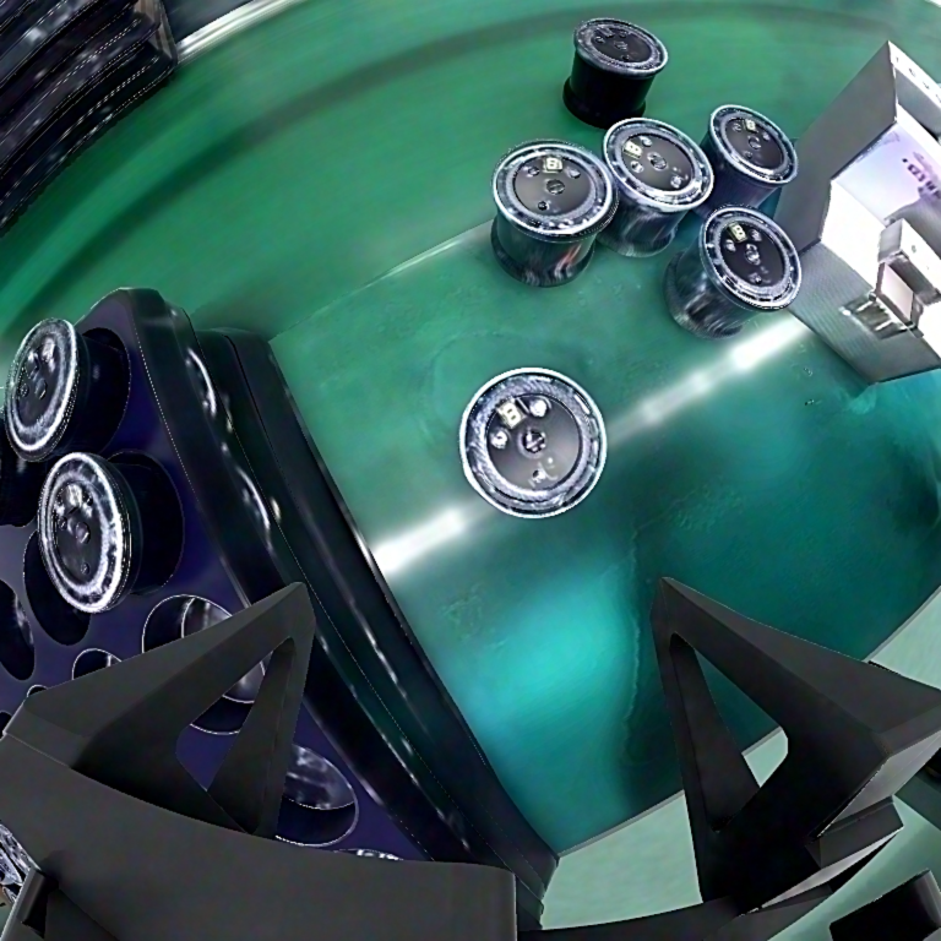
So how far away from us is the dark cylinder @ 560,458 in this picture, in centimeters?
about 22.0 centimeters
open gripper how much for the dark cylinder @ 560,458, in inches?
about 2.8 inches
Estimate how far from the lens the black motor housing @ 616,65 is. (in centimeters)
about 22.7 centimeters
